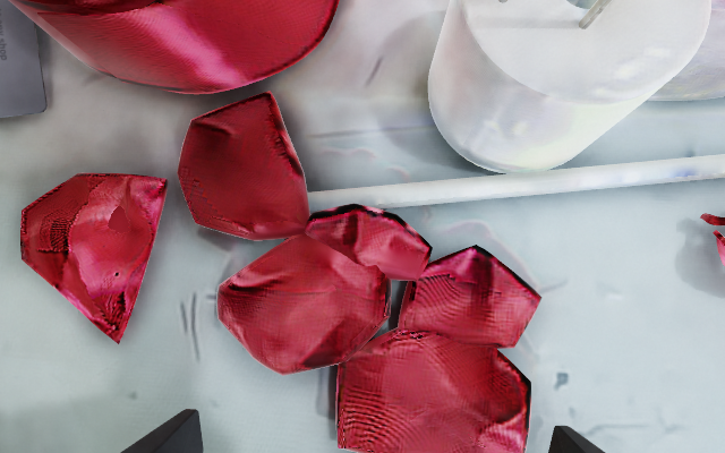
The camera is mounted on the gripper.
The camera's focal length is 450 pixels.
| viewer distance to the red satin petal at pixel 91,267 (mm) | 142 |
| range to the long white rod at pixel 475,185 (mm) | 143 |
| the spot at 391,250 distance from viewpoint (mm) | 131 |
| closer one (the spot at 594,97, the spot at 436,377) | spot at 594,97 |
